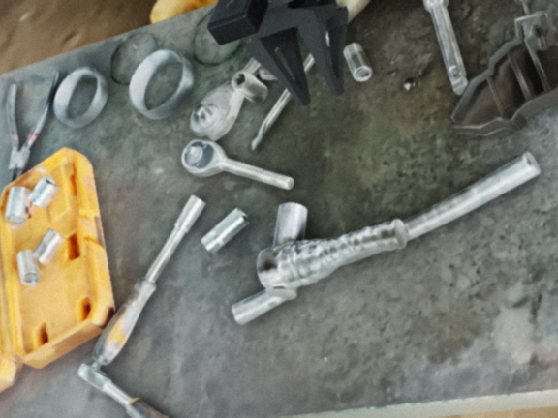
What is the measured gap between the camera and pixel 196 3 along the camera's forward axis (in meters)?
2.320

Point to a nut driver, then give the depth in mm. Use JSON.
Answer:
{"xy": [115, 330], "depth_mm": 1242}

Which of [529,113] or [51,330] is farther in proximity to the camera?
[51,330]

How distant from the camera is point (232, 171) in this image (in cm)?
125.1

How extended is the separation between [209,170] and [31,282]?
257mm

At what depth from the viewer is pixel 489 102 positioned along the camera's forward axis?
109.6cm

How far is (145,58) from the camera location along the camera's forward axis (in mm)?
1387

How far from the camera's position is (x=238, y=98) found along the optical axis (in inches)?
50.71

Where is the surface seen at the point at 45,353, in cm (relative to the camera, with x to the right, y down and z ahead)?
(-25.2, 15.6, 128.9)

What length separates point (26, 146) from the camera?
4.837 ft

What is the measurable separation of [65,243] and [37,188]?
77 mm

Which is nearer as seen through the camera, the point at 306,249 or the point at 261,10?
the point at 261,10

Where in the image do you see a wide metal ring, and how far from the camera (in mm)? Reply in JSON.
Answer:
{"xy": [166, 109], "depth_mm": 1345}

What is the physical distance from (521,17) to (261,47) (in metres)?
0.238

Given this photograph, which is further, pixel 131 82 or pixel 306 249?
pixel 131 82

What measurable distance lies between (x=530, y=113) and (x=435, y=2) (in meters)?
0.167

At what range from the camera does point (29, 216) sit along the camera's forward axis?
1.426 meters

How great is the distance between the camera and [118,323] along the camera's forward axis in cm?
124.4

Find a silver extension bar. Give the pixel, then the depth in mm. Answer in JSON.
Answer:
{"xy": [450, 49], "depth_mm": 1137}

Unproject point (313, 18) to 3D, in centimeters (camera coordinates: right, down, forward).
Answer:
(3.0, -16.4, 103.1)
